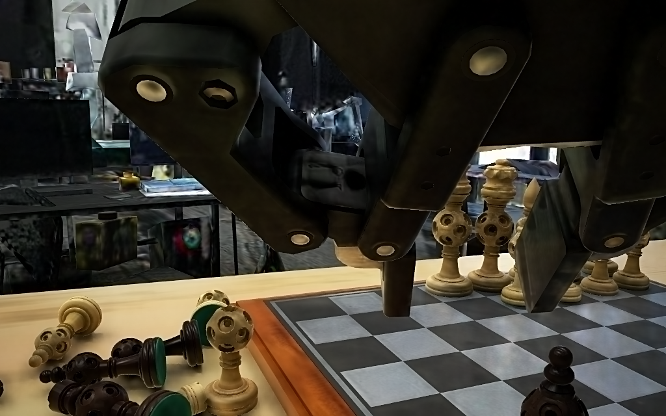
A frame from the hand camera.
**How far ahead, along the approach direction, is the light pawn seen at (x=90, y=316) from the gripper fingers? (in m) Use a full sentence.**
The approach depth from the fingertips to the light pawn seen at (x=90, y=316) is about 0.207 metres.

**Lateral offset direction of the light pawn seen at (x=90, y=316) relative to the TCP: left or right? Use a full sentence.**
For alignment with the light pawn seen at (x=90, y=316), the direction of travel is left.

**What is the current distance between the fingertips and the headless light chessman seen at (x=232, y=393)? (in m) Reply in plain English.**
Straight-line range from the fingertips to the headless light chessman seen at (x=232, y=393): 0.184 metres.

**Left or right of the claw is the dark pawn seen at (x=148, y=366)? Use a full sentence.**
To line up with the dark pawn seen at (x=148, y=366), the gripper must shift left.

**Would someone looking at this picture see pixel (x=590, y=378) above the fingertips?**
No.

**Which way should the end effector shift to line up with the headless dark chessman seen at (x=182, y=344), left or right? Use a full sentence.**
To grasp the headless dark chessman seen at (x=182, y=344), the jaws have to slide left.

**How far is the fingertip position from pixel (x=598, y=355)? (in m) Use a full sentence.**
The distance separating pixel (x=598, y=355) from the fingertips is 0.224 metres.

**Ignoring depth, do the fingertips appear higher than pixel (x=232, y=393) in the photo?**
Yes.

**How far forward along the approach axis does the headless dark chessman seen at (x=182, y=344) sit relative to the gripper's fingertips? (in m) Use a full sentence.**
Ignoring sideways offset, the headless dark chessman seen at (x=182, y=344) is ahead of the fingertips along the approach axis by 0.177 metres.

